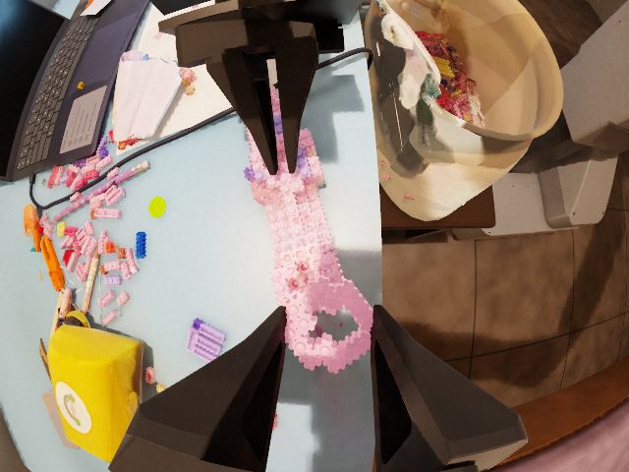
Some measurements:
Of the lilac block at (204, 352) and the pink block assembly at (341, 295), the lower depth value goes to the pink block assembly.
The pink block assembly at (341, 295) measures 3.7 centimetres across.
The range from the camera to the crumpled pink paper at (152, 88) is 21.5 centimetres.
